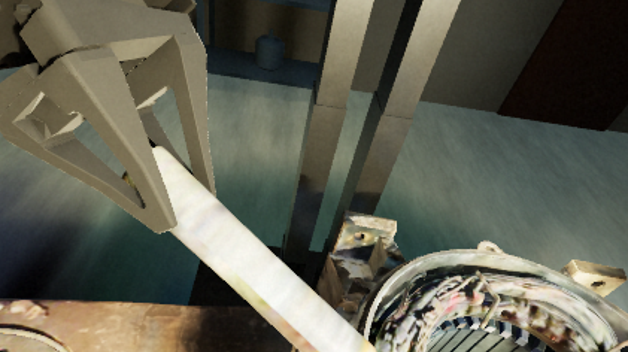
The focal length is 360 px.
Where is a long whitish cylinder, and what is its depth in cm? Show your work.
Pixel: (302, 324)
Edge pixels: (234, 288), (269, 250)
Span in the image = √((269 − 234)² + (288 − 250)²) = 52 px
Actual span ≈ 2.5 cm
Distance from the camera = focal length × actual span ÷ span in the image = 360 × 2.5 ÷ 52 = 17.3 cm
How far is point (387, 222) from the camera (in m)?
0.32
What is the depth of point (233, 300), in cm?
104.8
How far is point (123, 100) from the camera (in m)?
0.14
